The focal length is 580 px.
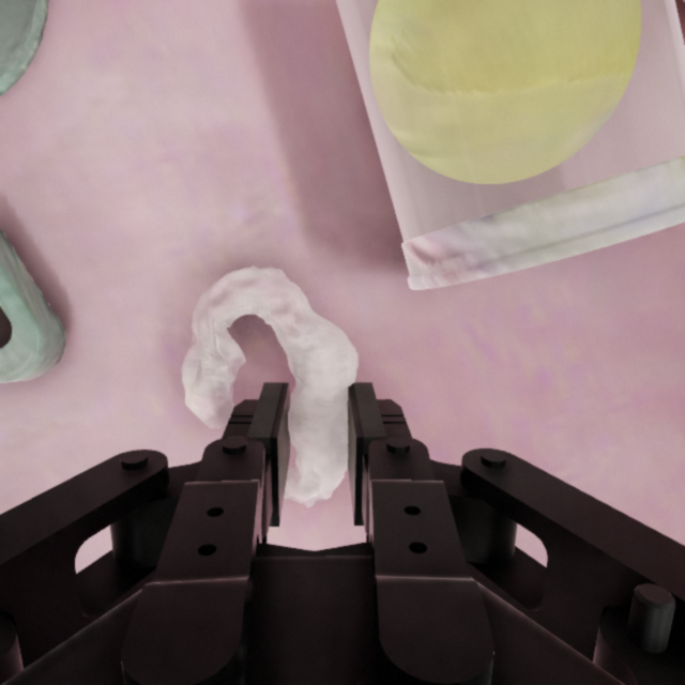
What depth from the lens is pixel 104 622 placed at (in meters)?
0.07

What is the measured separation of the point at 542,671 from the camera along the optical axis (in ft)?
0.22

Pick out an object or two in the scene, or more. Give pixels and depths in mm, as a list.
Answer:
- crumpled white scrap [329, 351]: 149 mm

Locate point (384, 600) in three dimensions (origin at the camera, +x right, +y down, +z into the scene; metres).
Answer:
(0.005, 0.029, 0.066)

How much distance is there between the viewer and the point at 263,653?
69mm

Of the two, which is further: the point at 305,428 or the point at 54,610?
the point at 305,428

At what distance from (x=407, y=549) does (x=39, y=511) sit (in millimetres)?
61

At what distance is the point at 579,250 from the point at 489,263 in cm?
1.7

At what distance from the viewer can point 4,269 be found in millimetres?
170

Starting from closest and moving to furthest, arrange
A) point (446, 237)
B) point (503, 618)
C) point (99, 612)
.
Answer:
point (503, 618) → point (99, 612) → point (446, 237)

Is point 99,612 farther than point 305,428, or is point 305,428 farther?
point 305,428

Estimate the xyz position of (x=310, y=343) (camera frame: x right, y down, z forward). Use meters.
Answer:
(-0.008, 0.000, 0.149)

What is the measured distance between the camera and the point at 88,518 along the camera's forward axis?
9.5 centimetres

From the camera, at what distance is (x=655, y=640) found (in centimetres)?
7.7

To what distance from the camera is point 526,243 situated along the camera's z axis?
116mm

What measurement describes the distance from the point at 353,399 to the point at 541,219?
0.06m

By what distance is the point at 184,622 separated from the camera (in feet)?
0.20

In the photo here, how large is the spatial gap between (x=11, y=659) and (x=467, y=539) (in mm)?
77
